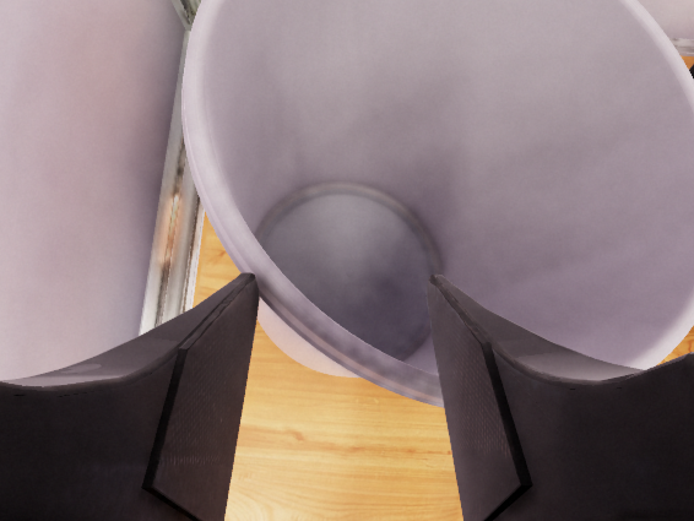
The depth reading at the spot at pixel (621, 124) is 26.0cm.
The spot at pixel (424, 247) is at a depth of 47.1cm.
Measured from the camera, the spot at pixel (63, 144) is 35.2cm away.
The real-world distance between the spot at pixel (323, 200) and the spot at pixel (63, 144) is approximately 22.1cm.
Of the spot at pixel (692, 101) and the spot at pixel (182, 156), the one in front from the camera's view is the spot at pixel (692, 101).
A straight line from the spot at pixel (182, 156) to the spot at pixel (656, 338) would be 50.5cm long.
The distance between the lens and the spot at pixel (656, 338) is 17.7cm.
